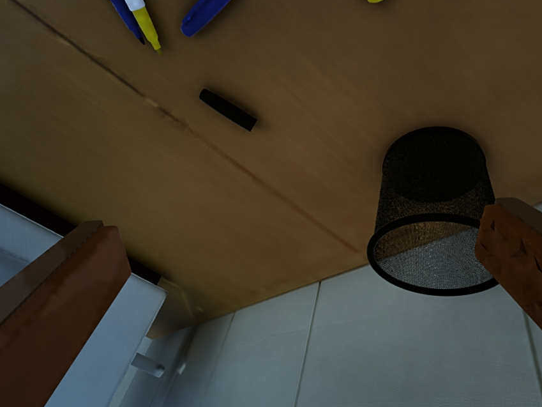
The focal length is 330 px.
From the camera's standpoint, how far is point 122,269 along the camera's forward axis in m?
0.069

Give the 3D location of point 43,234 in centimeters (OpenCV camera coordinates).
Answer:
(-35.2, 4.7, 52.4)

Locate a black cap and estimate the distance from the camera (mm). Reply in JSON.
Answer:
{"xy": [225, 105], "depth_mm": 283}

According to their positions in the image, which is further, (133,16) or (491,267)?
(133,16)

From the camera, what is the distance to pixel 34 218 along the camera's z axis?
0.544 metres

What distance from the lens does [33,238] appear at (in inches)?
20.25

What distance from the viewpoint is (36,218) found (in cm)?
54.5

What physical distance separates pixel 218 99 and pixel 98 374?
1.489 feet

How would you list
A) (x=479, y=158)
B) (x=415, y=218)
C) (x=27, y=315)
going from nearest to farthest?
1. (x=27, y=315)
2. (x=415, y=218)
3. (x=479, y=158)

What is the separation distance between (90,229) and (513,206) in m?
0.081

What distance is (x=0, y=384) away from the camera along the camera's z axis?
40 mm

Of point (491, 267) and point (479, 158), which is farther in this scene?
point (479, 158)

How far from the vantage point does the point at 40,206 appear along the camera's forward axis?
0.555 meters

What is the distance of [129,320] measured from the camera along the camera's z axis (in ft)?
1.806

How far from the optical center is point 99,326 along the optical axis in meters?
0.523

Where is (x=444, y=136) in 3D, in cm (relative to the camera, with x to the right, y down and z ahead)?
(13.2, -5.1, 24.5)

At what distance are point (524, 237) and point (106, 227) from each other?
2.95 inches

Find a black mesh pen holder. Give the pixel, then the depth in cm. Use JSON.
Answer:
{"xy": [449, 158], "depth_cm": 22.7}

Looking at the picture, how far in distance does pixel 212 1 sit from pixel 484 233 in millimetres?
227
